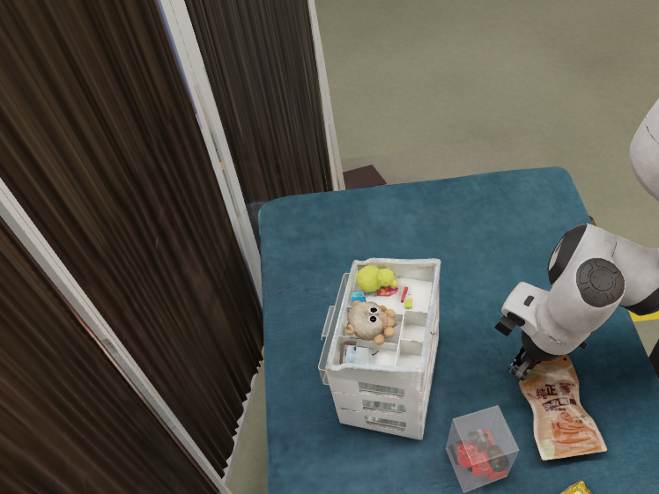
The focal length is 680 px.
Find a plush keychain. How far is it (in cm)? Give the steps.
Pixel: (361, 323)
Edges: (348, 315), (393, 328)
Apparent span = √((393 − 348)² + (328 − 315)²) = 47 px
True span ≈ 7.5 cm
Distance from the camera = focal length × true span ÷ apparent span = 680 × 7.5 ÷ 47 = 108.5 cm
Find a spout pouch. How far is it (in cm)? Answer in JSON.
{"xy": [571, 431], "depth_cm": 115.5}
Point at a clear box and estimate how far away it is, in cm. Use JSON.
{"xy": [484, 447], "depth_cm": 107.1}
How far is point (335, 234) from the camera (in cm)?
151.6
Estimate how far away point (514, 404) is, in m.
1.23
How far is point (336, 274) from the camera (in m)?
1.45
